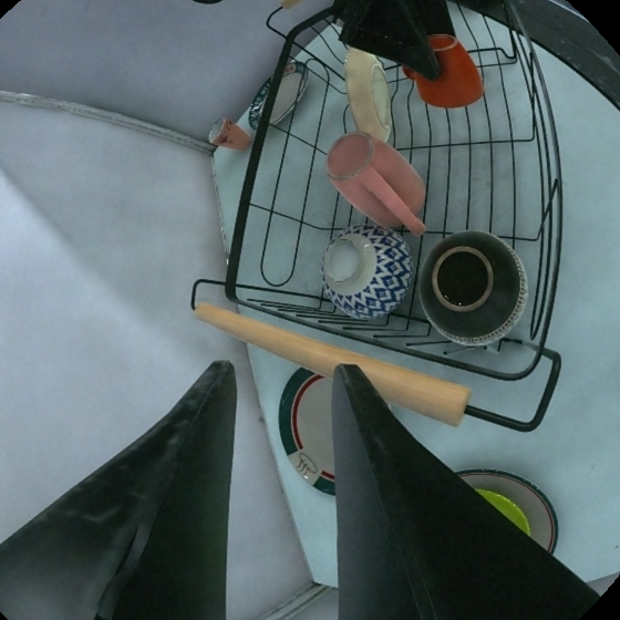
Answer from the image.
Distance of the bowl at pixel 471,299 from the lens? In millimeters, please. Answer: 208 mm
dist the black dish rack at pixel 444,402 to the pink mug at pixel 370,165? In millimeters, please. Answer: 208 mm
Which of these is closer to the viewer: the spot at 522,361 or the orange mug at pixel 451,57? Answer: The orange mug at pixel 451,57
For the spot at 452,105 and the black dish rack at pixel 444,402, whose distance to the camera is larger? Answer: The spot at 452,105
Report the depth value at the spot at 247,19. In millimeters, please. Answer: 440 mm
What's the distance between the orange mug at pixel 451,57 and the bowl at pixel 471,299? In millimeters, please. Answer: 202 mm
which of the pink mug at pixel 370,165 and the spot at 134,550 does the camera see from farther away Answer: The pink mug at pixel 370,165
